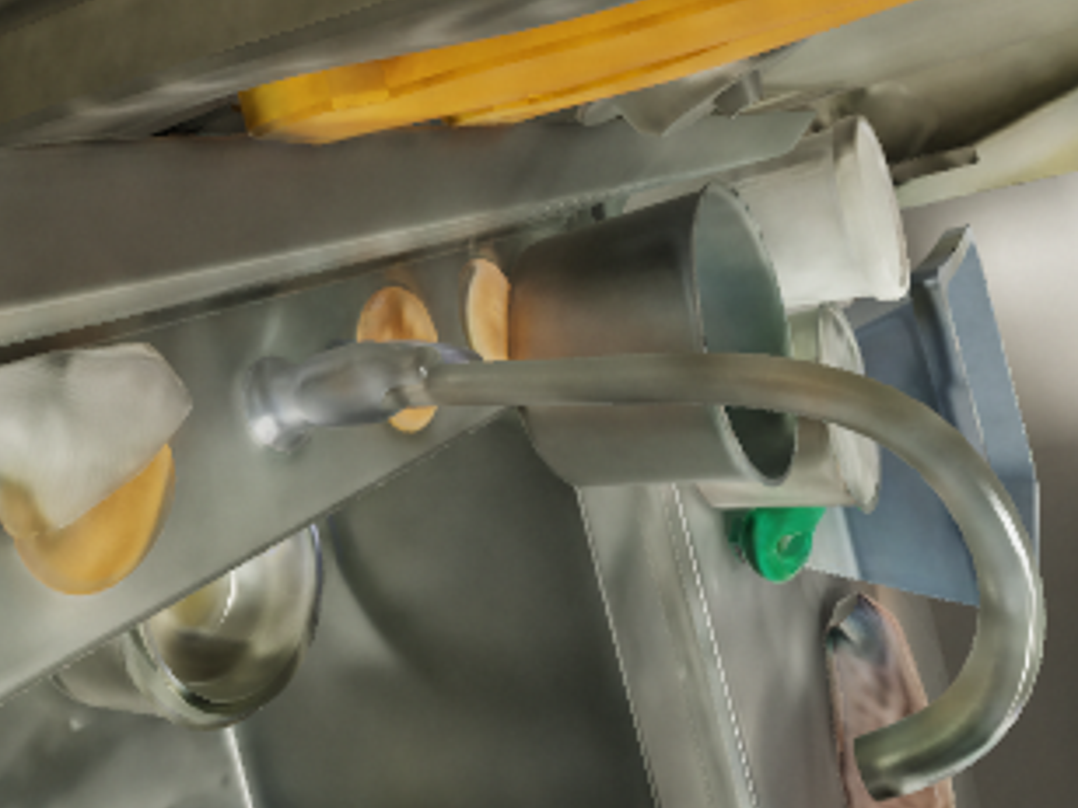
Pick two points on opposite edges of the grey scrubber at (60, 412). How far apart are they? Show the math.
Physical size ~ 5.0 cm
Opposite edges: (24, 360), (115, 489)
Size in pixels = sqrt((115 - 24)**2 + (489 - 360)**2) = 158 px
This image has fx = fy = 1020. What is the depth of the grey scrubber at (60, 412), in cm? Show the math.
Depth = focal length * physical size / size in pixels = 1020 * 5.0 / 158 = 32.3 cm
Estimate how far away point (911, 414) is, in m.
0.283
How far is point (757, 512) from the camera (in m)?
0.772
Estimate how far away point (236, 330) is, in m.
0.415
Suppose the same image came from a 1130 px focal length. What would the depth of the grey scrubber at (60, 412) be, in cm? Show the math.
Depth = focal length * physical size / size in pixels = 1130 * 5.0 / 158 = 35.8 cm
